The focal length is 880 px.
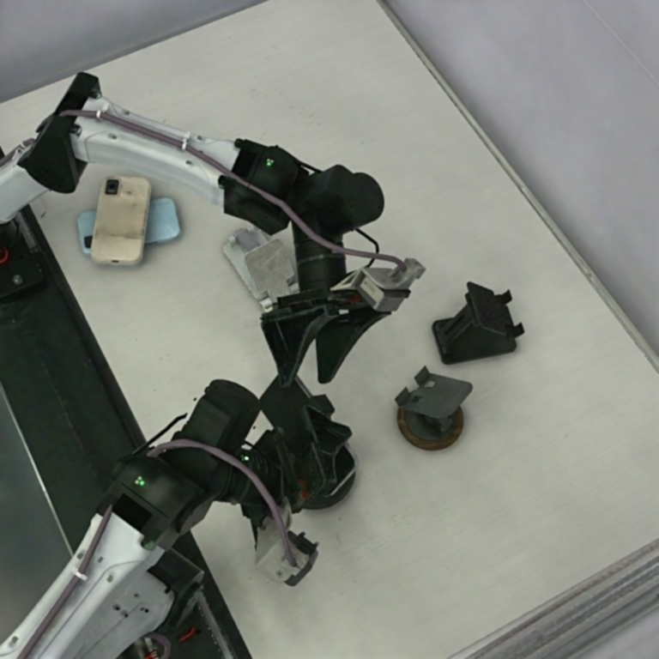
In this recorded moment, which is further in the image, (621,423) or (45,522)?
(621,423)

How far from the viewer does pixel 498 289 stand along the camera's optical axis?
1358 millimetres

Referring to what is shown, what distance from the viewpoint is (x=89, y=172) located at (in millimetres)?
1418

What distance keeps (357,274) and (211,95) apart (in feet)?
2.290

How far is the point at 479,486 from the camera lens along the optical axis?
4.015 feet

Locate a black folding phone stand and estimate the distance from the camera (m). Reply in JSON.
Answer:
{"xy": [479, 331], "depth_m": 1.316}

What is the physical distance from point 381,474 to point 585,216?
516mm

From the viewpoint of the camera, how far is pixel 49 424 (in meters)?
1.236

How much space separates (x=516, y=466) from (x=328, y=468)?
0.427m

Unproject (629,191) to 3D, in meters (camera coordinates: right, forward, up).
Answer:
(0.422, 1.240, 0.194)

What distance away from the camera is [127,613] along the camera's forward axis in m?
0.932

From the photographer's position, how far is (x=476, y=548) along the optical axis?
3.895 feet

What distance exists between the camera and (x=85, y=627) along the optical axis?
0.763 metres

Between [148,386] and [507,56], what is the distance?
74.4cm

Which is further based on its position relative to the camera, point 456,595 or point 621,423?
point 621,423

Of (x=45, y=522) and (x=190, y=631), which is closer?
(x=190, y=631)

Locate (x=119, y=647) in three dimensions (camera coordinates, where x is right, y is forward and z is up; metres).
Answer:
(-0.219, 0.919, -0.331)

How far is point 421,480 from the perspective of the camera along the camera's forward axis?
4.016 feet
